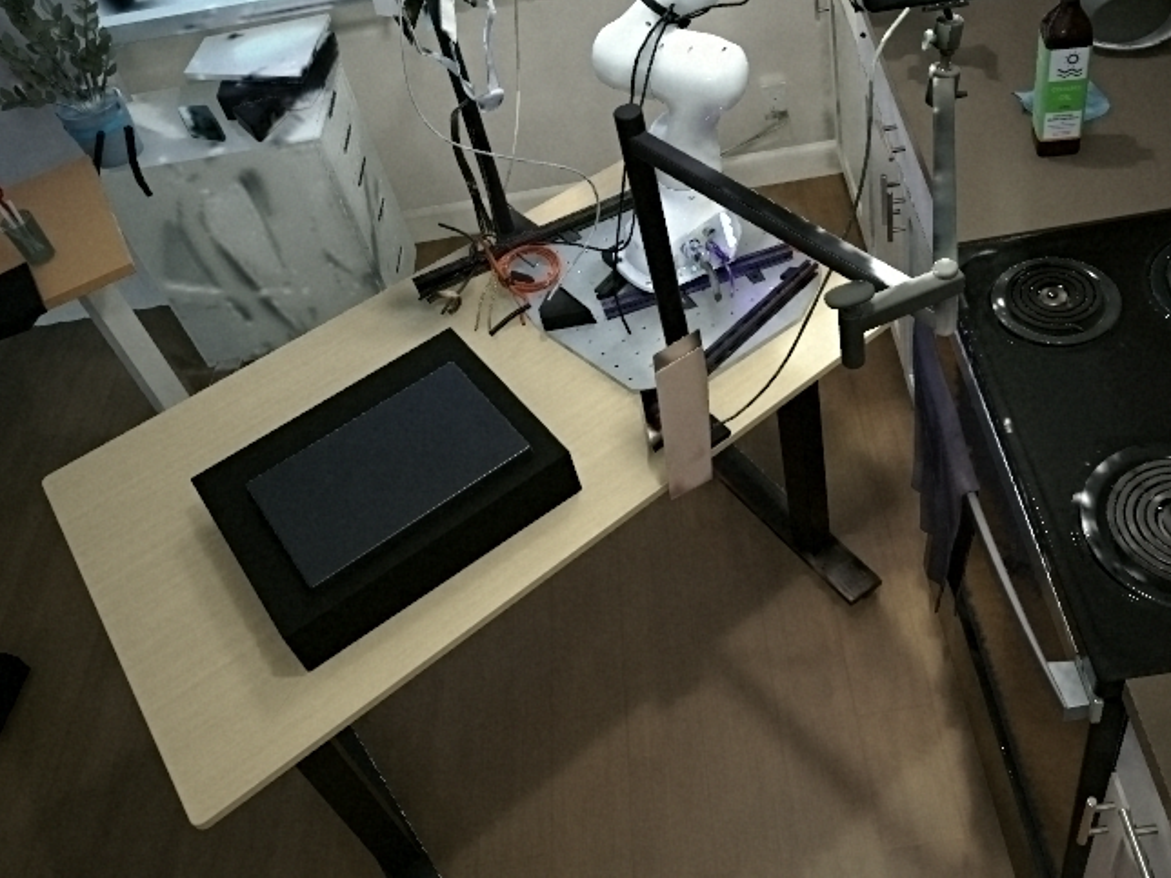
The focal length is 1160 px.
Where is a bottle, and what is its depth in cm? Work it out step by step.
Location: (1066, 91)
Edge pixels: (1036, 67), (1088, 73)
Size in the image = √((1088 − 1036)² + (73 − 67)²) = 52 px
Actual size ≈ 8.1 cm
Distance = focal length × actual size / size in the image = 1160 × 8.1 / 52 = 180.7 cm
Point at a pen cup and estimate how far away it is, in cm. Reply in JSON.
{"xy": [15, 228], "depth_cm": 237.8}
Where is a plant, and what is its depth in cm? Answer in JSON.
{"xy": [104, 106], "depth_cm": 274.0}
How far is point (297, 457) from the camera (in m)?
1.664
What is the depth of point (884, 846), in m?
2.103
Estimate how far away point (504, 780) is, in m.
2.290
